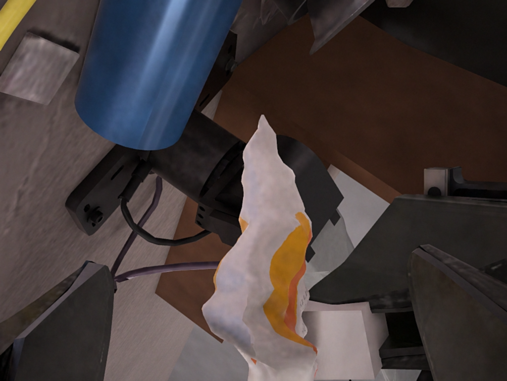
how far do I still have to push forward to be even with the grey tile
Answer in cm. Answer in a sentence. Ignoring sideways offset, the grey tile is ahead of the fingertips along the gripper's axis by 14.7 cm.
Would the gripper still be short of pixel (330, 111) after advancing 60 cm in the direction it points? no
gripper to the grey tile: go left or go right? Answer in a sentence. To reach the grey tile, the hand has to go left.
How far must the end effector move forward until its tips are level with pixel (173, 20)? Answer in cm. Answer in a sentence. Moving straight along its axis, the tool tip reaches the level of pixel (173, 20) after 15.2 cm.
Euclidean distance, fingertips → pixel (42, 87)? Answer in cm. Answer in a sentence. Right now, pixel (42, 87) is 19.9 cm from the gripper tips.
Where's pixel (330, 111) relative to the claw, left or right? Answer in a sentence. Pixel (330, 111) is positioned to the gripper's right.
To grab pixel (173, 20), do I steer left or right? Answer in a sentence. From the hand's current position, pixel (173, 20) is to the left.
